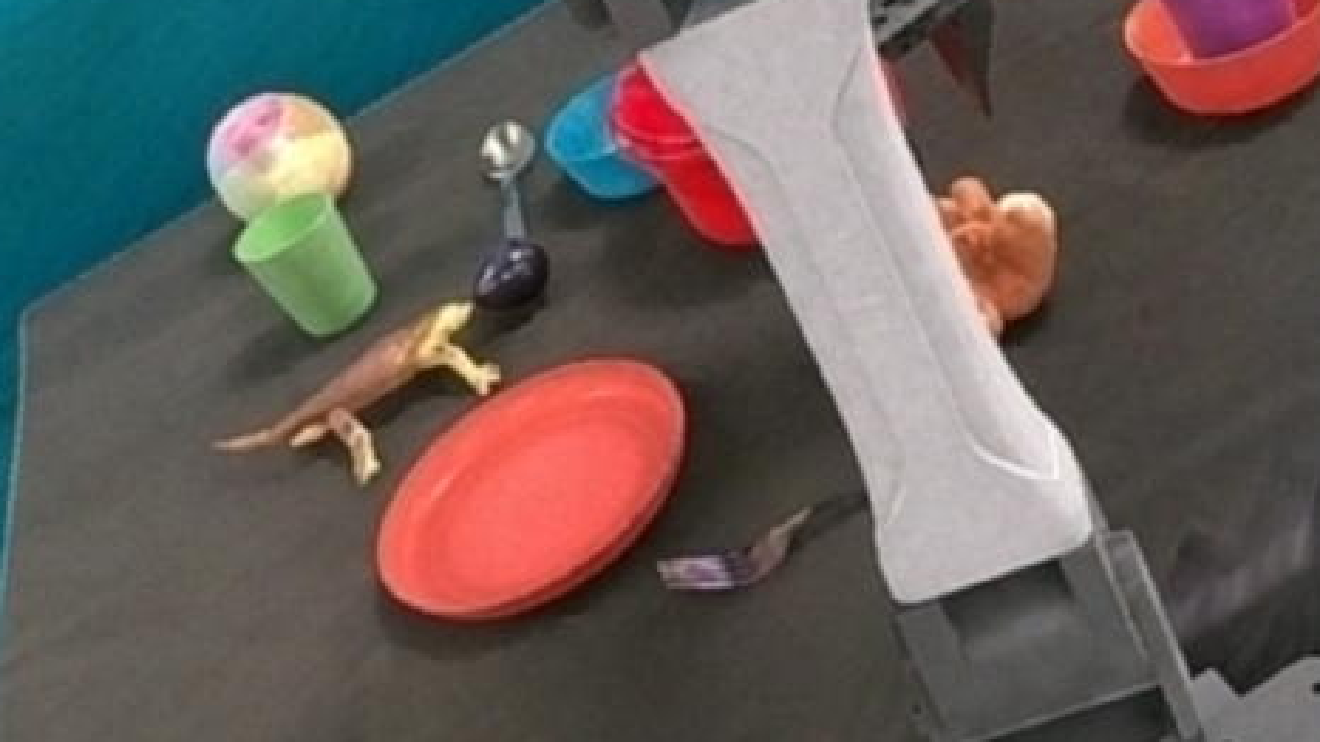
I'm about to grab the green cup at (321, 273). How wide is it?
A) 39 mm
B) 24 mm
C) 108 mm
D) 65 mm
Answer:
D) 65 mm
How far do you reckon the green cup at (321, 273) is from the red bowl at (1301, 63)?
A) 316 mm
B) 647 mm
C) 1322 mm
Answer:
B) 647 mm
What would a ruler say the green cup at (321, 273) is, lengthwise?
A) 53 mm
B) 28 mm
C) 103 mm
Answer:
C) 103 mm
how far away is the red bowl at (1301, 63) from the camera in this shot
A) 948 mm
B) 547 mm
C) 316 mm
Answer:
A) 948 mm
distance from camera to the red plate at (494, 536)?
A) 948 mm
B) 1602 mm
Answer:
A) 948 mm
